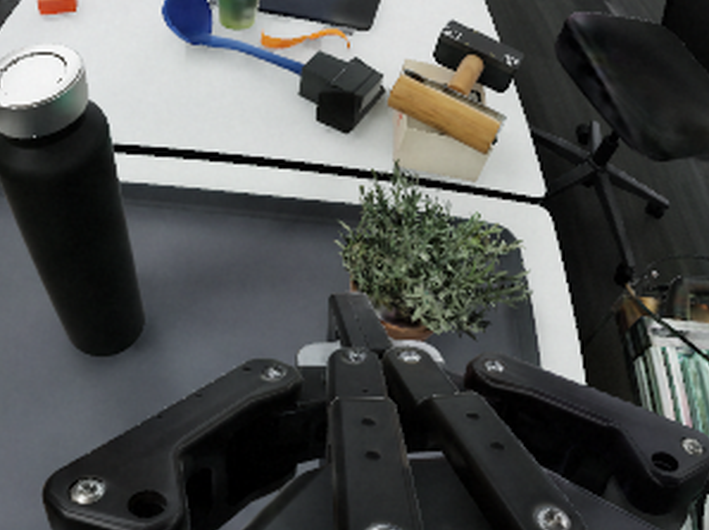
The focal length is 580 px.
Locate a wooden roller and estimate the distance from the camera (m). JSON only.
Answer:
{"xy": [479, 134], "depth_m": 0.586}

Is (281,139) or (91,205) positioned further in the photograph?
(281,139)

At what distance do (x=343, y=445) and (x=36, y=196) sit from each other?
26.7cm

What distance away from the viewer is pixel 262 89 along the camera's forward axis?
698 mm

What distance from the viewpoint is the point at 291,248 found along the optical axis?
0.55 m

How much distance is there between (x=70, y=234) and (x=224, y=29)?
1.784ft

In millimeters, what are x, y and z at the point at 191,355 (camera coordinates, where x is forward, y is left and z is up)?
(472, 136, -76)

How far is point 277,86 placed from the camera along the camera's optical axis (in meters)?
0.70

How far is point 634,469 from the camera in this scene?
0.315 ft

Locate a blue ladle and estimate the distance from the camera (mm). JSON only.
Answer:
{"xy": [355, 91], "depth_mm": 651}

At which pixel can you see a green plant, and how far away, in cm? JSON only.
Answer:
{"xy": [403, 300], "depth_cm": 41.7}

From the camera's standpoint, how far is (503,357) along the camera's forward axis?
0.427 ft

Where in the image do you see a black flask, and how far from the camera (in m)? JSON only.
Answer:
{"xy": [91, 284], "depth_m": 0.364}

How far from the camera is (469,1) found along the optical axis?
941mm

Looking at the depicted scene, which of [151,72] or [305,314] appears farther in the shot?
[151,72]

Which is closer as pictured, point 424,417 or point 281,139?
point 424,417

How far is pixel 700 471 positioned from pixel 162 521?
9.5 centimetres

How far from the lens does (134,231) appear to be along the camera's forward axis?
530 mm

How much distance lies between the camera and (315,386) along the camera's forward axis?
0.12 meters

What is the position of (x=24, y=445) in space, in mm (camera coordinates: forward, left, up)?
(395, 259, -144)

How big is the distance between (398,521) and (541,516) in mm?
21
